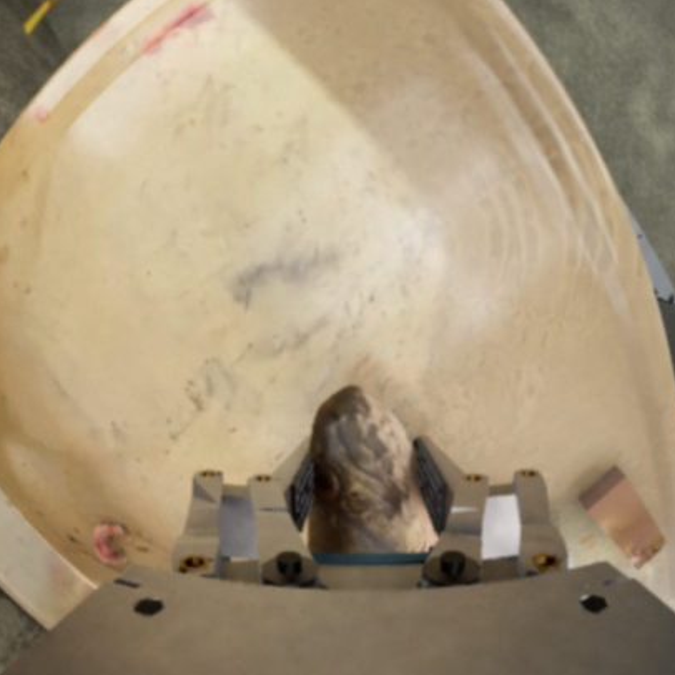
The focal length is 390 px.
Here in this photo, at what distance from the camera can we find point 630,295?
191mm

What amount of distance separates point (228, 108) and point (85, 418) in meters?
0.226

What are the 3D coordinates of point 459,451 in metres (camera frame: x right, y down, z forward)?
(0.078, 0.073, 0.234)

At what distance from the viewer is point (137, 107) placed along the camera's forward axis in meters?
0.178

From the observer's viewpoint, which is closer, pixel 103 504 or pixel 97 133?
pixel 97 133

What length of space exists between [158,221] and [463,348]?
18.7 cm

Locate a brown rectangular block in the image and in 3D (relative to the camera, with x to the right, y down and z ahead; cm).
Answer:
(614, 491), at (20.5, 11.6, 22.3)

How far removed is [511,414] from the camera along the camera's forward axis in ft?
0.738

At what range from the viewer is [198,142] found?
0.185 m

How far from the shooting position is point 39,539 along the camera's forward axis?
0.939 feet

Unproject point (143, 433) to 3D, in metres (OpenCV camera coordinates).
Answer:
(-0.133, 0.064, 0.239)

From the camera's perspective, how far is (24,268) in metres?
0.208

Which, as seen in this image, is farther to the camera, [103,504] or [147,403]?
[103,504]

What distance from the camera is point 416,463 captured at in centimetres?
17.1

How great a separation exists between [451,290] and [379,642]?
0.187 meters

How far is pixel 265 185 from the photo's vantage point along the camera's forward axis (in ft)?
0.627

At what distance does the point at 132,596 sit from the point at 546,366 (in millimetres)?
235

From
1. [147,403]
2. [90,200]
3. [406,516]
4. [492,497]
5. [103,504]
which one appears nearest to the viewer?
[492,497]
